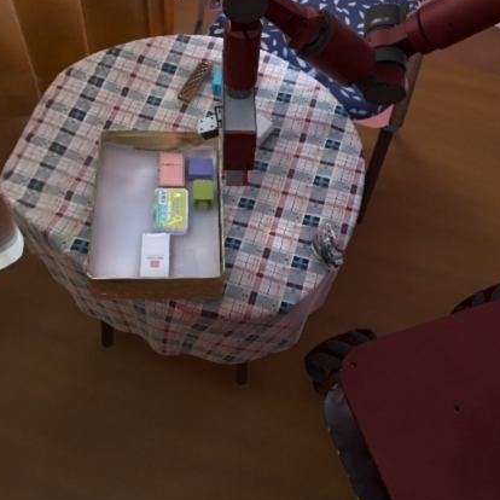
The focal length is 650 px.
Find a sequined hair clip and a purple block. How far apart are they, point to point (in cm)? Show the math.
Sequined hair clip: pixel (329, 254), depth ~ 102.2 cm
Purple block: pixel (202, 169), depth ~ 108.0 cm
Gap across the image ~ 25.0 cm
Depth gap = 108.0 - 102.2 = 5.8 cm
Straight-line distance = sqrt(gap across the image**2 + depth gap**2) = sqrt(25.0**2 + 5.8**2) = 25.7 cm
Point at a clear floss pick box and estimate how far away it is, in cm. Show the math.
Pixel: (174, 215)
Edge pixels: (152, 211), (188, 211)
Size in the image = 188 - 152 = 36 px
Actual size ~ 5.6 cm
Distance from the camera = focal length * actual size / size in the image = 650 * 5.6 / 36 = 101.1 cm
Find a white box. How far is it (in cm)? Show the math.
Pixel: (160, 256)
Edge pixels: (141, 254), (168, 255)
Size in the image = sqrt((168 - 141)**2 + (255 - 254)**2) = 27 px
Actual size ~ 4.1 cm
Distance from the camera = focal length * actual size / size in the image = 650 * 4.1 / 27 = 98.7 cm
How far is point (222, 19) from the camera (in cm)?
142.8
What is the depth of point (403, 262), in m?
1.723
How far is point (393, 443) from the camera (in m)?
1.116
